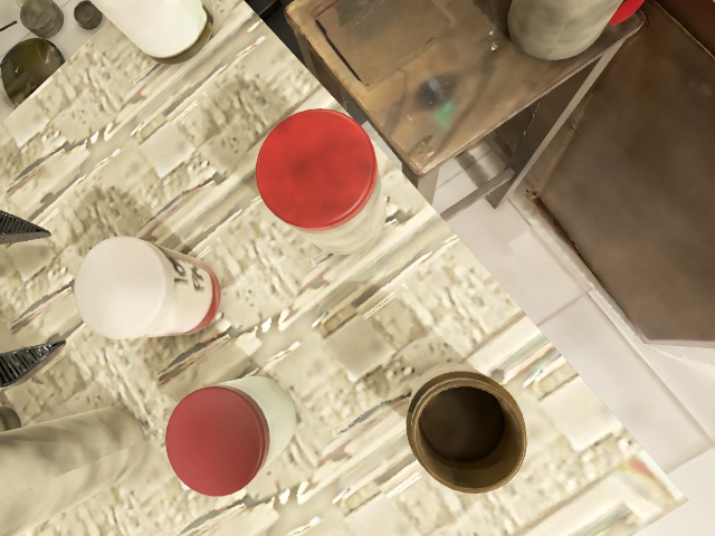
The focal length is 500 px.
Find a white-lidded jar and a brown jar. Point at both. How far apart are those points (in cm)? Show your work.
White-lidded jar: at (149, 295), depth ≈ 44.4 cm
Brown jar: at (448, 399), depth ≈ 43.5 cm
Offset in the image plane ≈ 27.6 cm
Depth offset = 44.4 - 43.5 = 0.9 cm
Straight-line distance = sqrt(offset in the image plane^2 + depth offset^2) = sqrt(27.6^2 + 0.9^2) = 27.6 cm
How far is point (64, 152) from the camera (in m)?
0.654
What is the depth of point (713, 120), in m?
0.565
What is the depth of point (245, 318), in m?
0.568
